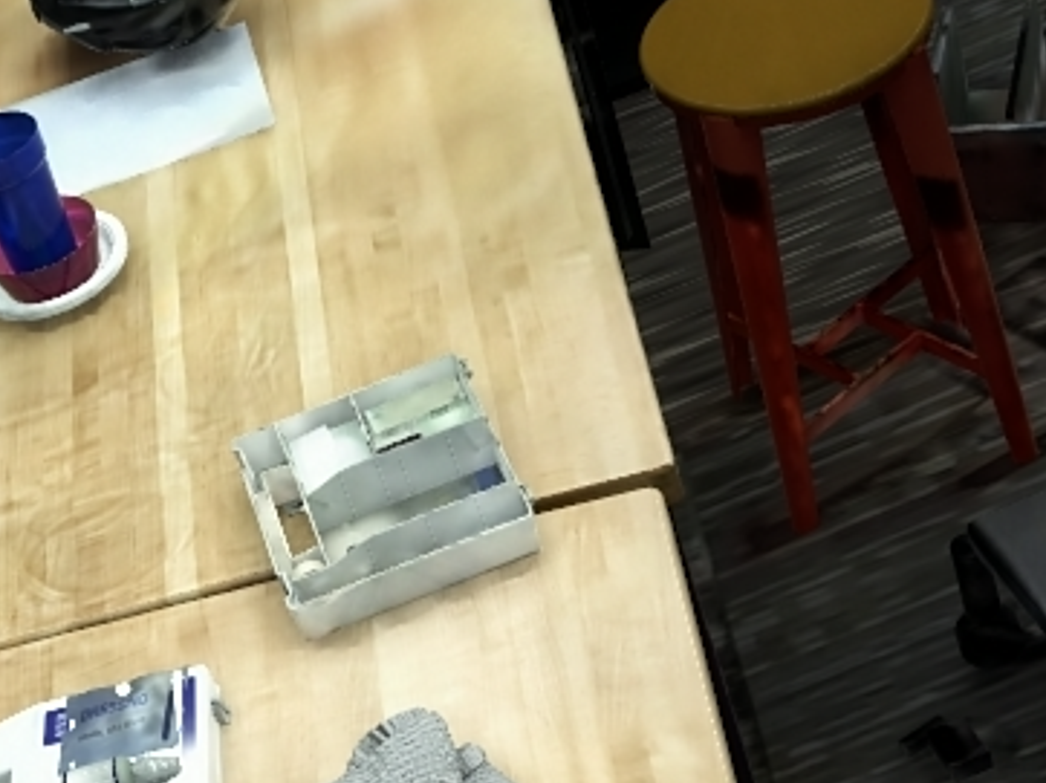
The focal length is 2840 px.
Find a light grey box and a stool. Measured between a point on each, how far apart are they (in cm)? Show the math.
Light grey box: pixel (460, 507), depth: about 218.5 cm
Stool: pixel (755, 33), depth: about 320.5 cm
Gap across the image: about 64.4 cm
Depth gap = 320.5 - 218.5 = 102.0 cm
Total distance = sqrt(gap across the image^2 + depth gap^2) = sqrt(64.4^2 + 102.0^2) = 120.6 cm
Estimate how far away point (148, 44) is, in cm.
291.6
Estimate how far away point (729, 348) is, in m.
3.604
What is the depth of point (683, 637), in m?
2.067
